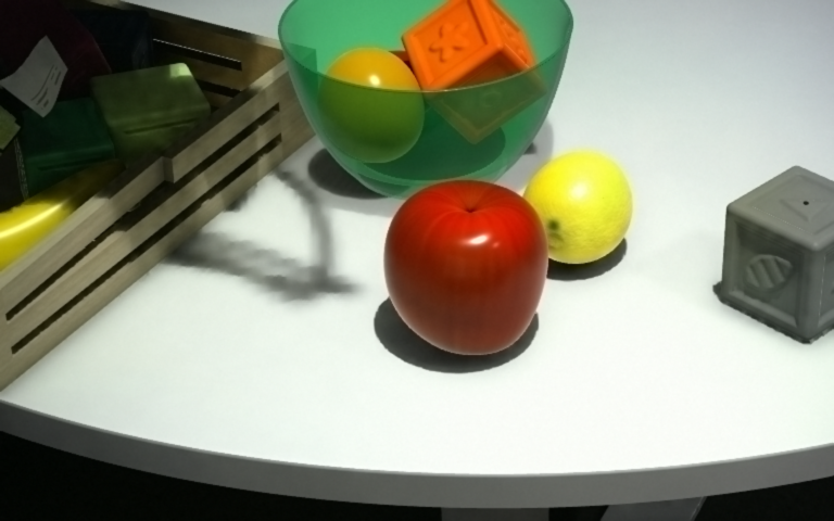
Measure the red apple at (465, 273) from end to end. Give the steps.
Actual span ≈ 8.1 cm
Endpoints: (465, 180), (465, 354)
Span in pixels = 354 − 180 = 174 px
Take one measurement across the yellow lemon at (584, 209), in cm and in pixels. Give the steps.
Actual span ≈ 5.3 cm
Endpoints: (561, 156), (604, 256)
Span in pixels = √((604 − 561)² + (256 − 156)²) = 109 px
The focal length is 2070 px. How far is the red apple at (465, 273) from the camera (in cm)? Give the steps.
Depth = focal length × actual span ÷ span in pixels = 2070 × 8.1 ÷ 174 = 96.4 cm
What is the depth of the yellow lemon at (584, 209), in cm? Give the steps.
Depth = focal length × actual span ÷ span in pixels = 2070 × 5.3 ÷ 109 = 100.7 cm
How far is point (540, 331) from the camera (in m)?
0.975
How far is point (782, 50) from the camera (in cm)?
120.8
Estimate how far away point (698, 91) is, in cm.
116.9
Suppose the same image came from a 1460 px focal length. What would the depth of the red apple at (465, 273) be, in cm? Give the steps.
Depth = focal length × actual span ÷ span in pixels = 1460 × 8.1 ÷ 174 = 68.0 cm
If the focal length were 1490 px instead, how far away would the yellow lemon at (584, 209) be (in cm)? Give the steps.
Depth = focal length × actual span ÷ span in pixels = 1490 × 5.3 ÷ 109 = 72.4 cm
